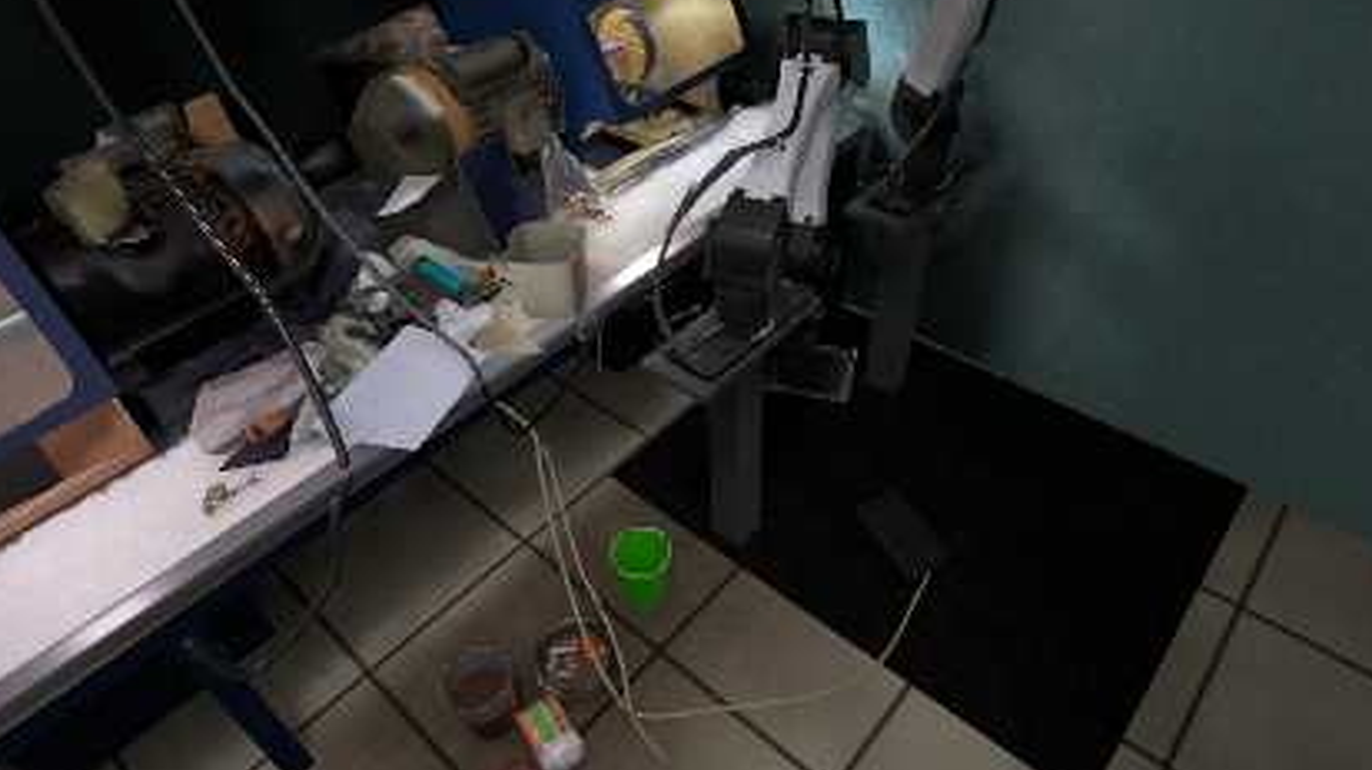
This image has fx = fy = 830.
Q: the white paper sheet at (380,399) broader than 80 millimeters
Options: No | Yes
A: Yes
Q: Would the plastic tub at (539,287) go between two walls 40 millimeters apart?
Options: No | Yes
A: No
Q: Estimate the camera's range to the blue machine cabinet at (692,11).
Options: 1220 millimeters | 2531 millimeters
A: 1220 millimeters
